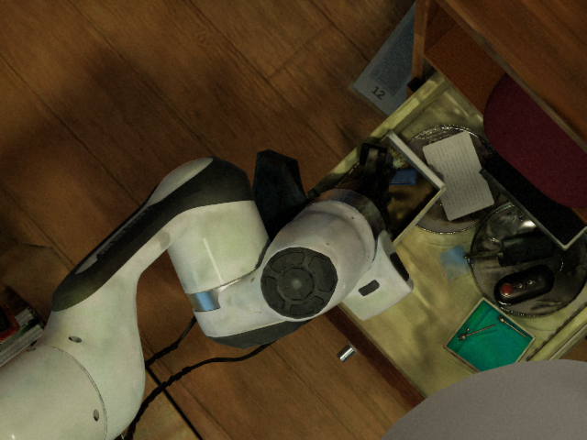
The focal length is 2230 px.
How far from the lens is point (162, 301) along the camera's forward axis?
11.160 feet

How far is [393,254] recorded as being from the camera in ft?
7.16

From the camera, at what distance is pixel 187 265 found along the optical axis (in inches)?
82.99

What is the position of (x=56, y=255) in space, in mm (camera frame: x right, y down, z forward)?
(-284, 42, 2671)

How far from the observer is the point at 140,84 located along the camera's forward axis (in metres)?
3.45

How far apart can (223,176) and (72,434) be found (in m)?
0.32

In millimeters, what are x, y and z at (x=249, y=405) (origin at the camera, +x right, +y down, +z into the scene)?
(-66, 281, 3371)

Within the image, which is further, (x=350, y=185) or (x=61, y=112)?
(x=61, y=112)

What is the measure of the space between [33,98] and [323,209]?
1.40 meters

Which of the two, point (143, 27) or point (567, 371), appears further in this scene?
point (143, 27)

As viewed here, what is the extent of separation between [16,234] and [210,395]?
0.39 metres

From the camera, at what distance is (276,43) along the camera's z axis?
11.332 feet

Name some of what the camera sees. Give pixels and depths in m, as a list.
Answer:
- blue paper note (448, 257): 2.402 m
- car key fob (510, 295): 2.371 m
- small teal box (504, 352): 2.383 m
- white card (450, 159): 2.409 m

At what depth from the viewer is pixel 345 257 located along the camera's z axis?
2065mm

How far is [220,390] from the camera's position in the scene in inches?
132.94

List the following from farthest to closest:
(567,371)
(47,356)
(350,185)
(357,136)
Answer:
(357,136) → (350,185) → (47,356) → (567,371)

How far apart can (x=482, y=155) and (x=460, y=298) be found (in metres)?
0.16

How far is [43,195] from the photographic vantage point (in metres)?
3.44
